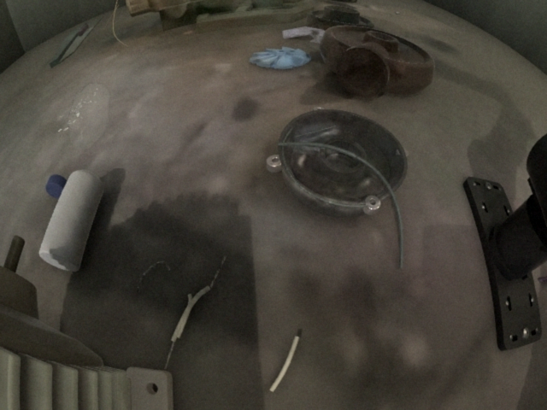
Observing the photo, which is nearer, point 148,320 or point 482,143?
point 148,320

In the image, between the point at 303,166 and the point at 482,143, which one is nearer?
the point at 303,166

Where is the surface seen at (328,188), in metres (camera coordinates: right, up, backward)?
(0.051, 0.015, -0.228)

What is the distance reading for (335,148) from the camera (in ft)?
0.66

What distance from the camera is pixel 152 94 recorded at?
1.168 ft

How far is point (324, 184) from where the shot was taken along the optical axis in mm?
230

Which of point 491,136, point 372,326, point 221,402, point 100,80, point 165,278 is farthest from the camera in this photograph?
point 100,80

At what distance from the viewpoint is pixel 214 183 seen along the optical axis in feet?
0.80

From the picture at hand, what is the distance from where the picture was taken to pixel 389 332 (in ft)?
0.52

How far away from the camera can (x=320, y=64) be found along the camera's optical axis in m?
0.41

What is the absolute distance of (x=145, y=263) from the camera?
0.19m

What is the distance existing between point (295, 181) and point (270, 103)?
169 millimetres

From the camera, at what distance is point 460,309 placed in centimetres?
16.3

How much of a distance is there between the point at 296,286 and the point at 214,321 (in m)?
0.07

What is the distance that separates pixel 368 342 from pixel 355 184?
142 millimetres

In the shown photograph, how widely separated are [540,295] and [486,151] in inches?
8.88

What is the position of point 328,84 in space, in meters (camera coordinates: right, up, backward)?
(0.087, 0.190, -0.359)
